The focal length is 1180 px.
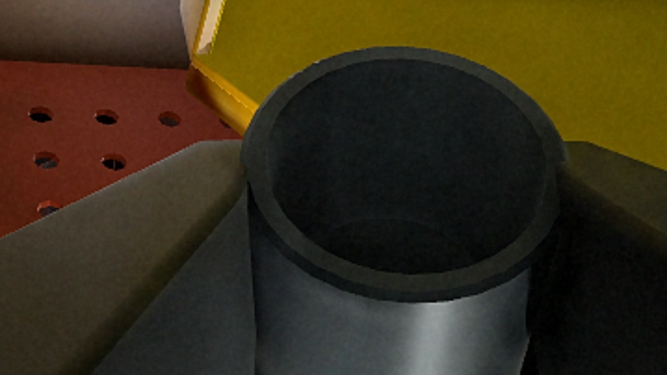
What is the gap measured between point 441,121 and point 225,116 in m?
0.097

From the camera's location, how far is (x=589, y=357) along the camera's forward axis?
0.226 ft

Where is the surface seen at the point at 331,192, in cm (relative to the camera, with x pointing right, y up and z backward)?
(0.0, 0.0, -9.1)

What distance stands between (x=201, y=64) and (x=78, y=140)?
0.046 metres

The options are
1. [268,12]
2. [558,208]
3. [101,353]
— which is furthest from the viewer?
[268,12]

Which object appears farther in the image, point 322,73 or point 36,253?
point 322,73

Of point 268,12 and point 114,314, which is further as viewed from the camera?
point 268,12

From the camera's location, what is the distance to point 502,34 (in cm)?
19.9

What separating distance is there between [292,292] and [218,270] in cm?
1.0

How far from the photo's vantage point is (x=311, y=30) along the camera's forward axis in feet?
0.609

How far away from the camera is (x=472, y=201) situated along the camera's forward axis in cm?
8.9

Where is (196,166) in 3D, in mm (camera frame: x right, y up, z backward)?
(-9, 1, -74)

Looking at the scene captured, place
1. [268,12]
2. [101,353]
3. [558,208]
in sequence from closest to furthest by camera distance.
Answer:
[101,353]
[558,208]
[268,12]

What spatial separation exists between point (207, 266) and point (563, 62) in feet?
0.482

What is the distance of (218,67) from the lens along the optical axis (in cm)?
17.4

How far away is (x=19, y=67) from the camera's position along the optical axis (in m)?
0.221

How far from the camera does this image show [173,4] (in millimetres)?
225

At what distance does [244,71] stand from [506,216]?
0.095 meters

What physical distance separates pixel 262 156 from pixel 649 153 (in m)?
0.126

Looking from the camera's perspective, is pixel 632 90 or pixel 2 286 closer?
pixel 2 286

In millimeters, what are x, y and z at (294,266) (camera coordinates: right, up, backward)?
(-2, -5, -71)

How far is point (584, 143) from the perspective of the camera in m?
0.082

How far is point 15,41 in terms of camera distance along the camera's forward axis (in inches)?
8.79
